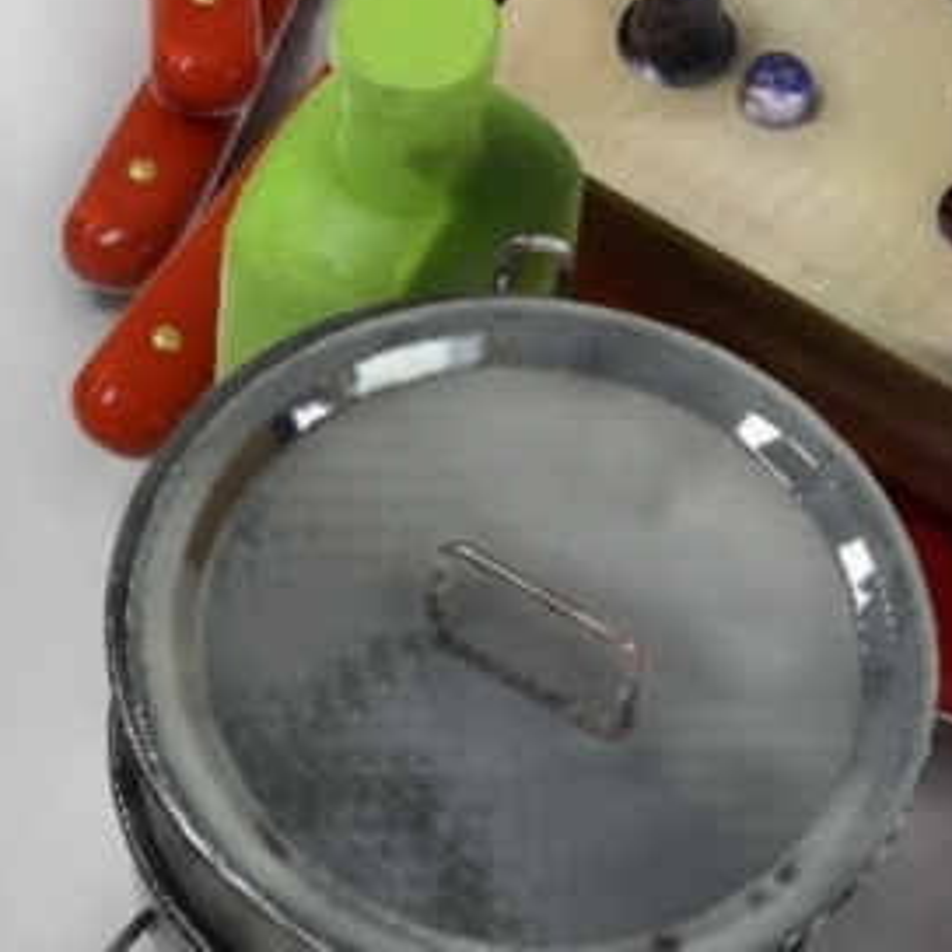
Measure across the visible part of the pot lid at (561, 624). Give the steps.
Physical span ≈ 10.0 cm
Edge pixels: (126, 624), (933, 624)
Span in pixels = 933 - 126 = 807 px
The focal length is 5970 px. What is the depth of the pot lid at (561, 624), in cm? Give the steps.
Distance from the camera = focal length · physical span / span in pixels = 5970 · 10.0 / 807 = 74.0 cm
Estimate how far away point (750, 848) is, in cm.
71.8
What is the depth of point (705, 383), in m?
0.76
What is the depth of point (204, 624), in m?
0.73
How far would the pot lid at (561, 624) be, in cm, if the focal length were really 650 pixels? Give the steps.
Distance from the camera = focal length · physical span / span in pixels = 650 · 10.0 / 807 = 8.1 cm
